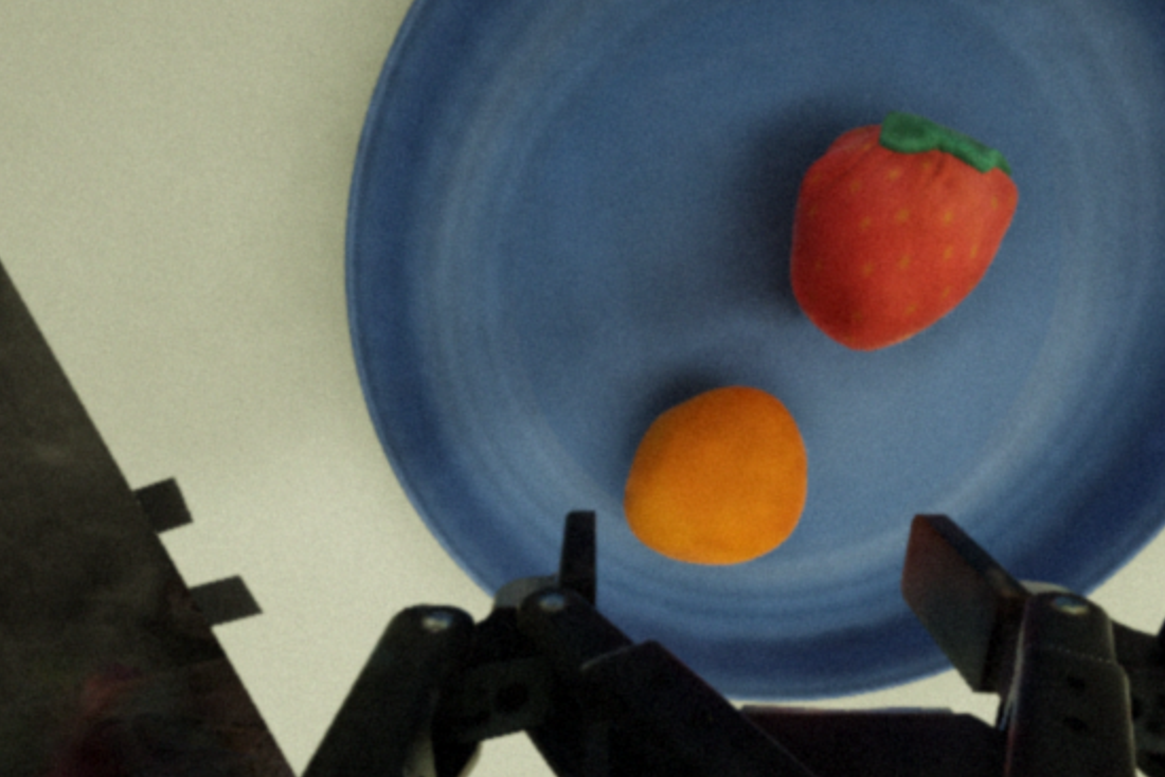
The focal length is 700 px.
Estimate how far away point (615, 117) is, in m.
0.20
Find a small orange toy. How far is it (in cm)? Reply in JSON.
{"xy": [746, 452], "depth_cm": 19.1}
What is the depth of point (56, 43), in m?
0.20
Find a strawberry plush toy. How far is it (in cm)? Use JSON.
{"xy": [905, 212], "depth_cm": 15.9}
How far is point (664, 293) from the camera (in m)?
0.22
